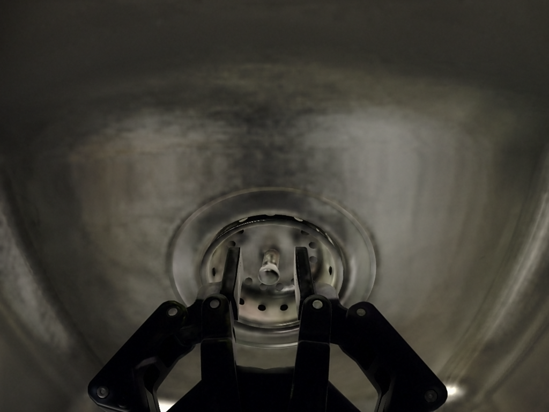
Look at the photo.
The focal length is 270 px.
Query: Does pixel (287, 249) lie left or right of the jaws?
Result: Right.
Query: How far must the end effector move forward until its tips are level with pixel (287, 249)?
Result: 1.5 cm.
